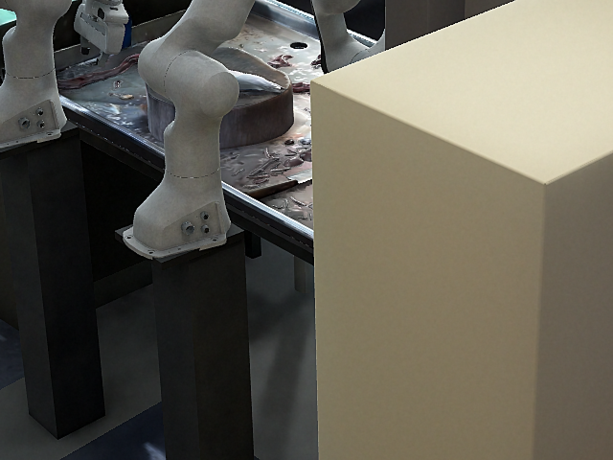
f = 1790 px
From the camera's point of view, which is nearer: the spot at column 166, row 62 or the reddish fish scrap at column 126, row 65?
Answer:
the spot at column 166, row 62
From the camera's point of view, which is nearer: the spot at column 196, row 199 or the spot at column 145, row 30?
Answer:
the spot at column 196, row 199
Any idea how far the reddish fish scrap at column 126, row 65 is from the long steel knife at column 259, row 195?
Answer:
around 0.82m
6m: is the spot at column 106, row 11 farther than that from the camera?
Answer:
no
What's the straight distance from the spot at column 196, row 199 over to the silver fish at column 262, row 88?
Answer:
around 0.66m
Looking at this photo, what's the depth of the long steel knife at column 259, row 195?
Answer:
around 3.89m
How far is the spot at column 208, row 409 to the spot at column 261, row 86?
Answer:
around 0.81m
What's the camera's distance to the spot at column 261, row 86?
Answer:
around 4.16m
